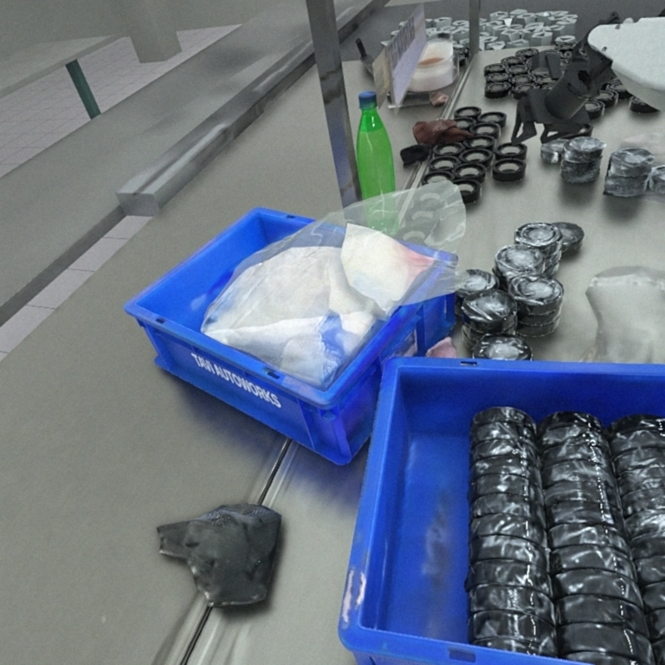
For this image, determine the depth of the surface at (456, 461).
64.4 cm.
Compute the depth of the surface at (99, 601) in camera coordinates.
59.4 cm.
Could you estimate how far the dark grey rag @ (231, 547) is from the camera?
57.9 cm.
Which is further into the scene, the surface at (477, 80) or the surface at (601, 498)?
The surface at (477, 80).
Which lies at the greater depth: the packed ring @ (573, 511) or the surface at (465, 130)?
The surface at (465, 130).
